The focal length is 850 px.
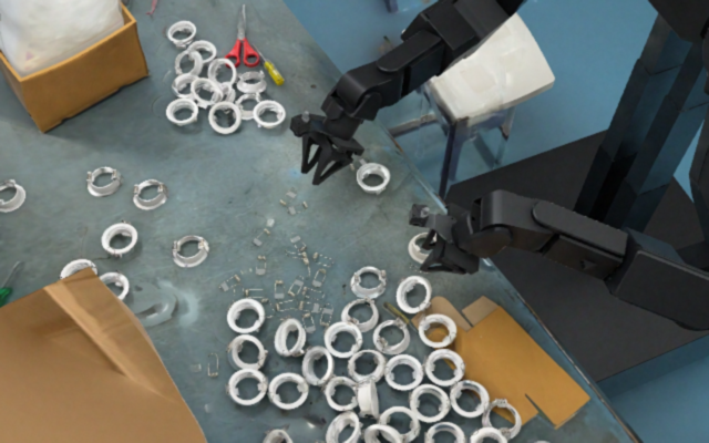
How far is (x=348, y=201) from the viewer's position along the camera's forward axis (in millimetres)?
1562

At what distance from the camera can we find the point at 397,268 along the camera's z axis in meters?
1.488

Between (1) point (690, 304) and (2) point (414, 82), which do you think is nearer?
(1) point (690, 304)

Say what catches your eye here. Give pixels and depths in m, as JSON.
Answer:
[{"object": "white housing", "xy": [372, 320], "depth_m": 1.425}, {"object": "brown cardboard box", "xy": [91, 72], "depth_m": 1.600}]

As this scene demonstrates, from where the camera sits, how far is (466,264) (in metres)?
1.307

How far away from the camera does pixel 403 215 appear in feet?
5.073

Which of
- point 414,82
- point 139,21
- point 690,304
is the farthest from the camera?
point 139,21

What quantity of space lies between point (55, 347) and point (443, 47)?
2.685 ft

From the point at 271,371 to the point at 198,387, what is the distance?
12.0cm

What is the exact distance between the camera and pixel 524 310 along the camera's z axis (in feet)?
4.744

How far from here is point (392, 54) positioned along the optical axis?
1456 millimetres

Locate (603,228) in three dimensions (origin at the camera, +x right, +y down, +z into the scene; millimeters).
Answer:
(367, 11, 1253)

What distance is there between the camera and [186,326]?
4.685 ft

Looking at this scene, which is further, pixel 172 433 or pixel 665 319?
pixel 665 319

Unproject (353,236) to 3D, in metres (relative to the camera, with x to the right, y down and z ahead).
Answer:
(-0.001, 0.027, 1.522)

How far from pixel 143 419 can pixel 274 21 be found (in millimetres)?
962

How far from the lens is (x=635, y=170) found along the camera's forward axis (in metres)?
1.718

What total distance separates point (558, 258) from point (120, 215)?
78.3 cm
